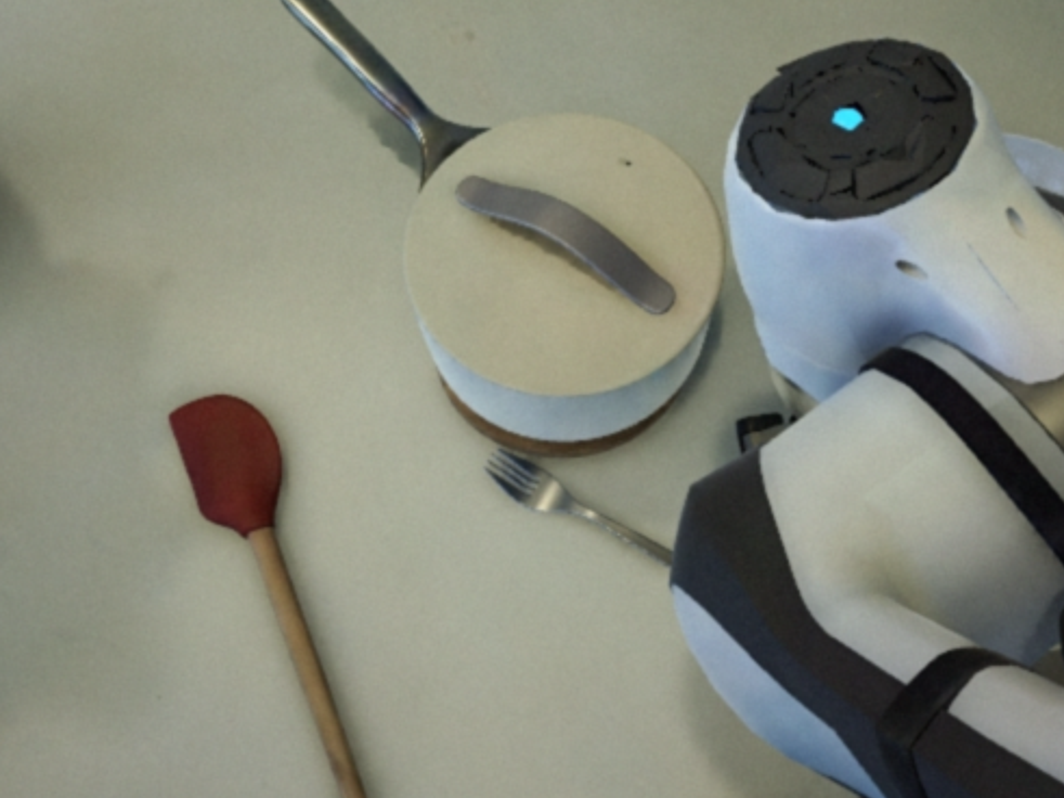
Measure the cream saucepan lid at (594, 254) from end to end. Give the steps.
True size ≈ 20.0 cm
Endpoints: (403, 254), (725, 254)
Apparent size = 725 − 403 = 322 px
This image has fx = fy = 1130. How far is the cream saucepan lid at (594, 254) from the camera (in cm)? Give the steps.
Distance = focal length × true size ÷ apparent size = 1130 × 20.0 ÷ 322 = 70.2 cm
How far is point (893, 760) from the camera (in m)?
0.230
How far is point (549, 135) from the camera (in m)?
0.743
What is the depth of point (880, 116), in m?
0.323
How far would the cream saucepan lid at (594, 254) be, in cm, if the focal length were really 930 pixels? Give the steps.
Distance = focal length × true size ÷ apparent size = 930 × 20.0 ÷ 322 = 57.8 cm
